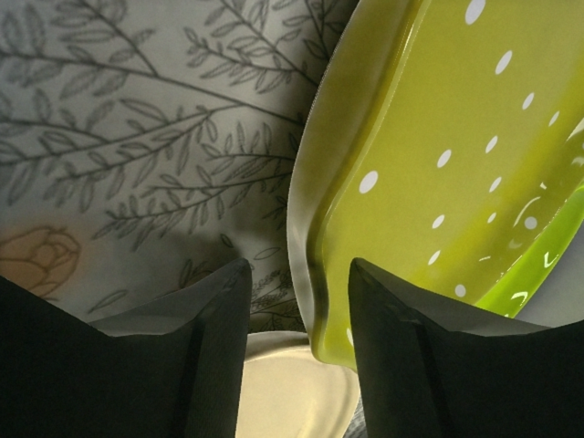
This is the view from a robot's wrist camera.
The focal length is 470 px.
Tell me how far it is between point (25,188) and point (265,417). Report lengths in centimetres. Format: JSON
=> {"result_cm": 13.0}
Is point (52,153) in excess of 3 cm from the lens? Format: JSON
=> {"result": true}
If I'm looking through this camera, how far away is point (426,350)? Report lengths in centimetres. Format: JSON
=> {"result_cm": 6.2}
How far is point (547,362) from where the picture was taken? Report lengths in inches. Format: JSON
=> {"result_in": 1.4}
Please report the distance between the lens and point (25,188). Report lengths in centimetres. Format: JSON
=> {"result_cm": 7.7}
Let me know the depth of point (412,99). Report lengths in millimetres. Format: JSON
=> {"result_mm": 120}
